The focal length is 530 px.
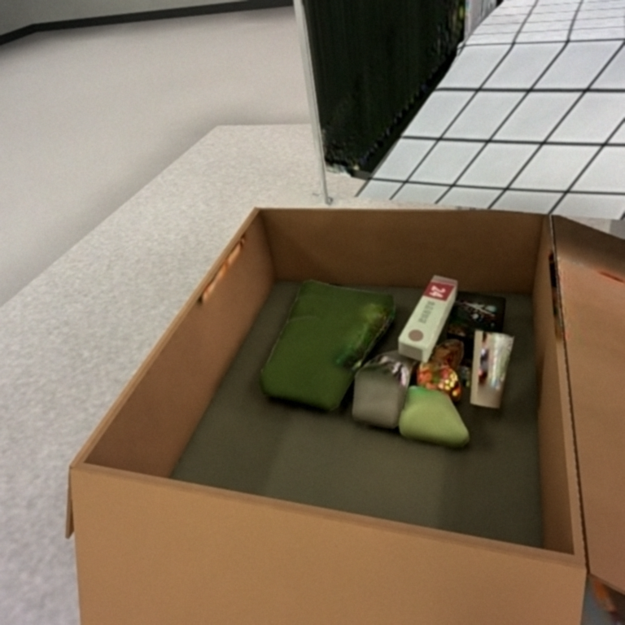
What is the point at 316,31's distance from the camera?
1.363m

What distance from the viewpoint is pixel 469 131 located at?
0.560m

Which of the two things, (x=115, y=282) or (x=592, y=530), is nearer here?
(x=592, y=530)

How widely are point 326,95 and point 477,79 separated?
100.4 cm

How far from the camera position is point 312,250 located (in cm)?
79.9

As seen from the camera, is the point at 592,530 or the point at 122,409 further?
the point at 122,409

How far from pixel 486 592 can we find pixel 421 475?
0.194 meters

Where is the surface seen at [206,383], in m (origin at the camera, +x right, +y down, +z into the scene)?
(-0.133, 0.089, 0.659)

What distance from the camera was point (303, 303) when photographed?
732mm

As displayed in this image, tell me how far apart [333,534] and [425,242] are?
460 mm

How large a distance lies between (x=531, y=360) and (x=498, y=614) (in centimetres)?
35.7

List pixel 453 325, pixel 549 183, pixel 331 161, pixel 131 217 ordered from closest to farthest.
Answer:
pixel 549 183
pixel 453 325
pixel 331 161
pixel 131 217

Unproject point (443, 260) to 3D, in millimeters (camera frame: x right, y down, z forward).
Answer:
(186, -73, 747)

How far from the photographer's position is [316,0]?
1314 mm

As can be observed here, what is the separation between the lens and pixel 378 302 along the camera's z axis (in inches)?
28.67

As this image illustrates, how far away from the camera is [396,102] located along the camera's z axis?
132.1cm

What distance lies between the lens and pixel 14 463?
1046mm
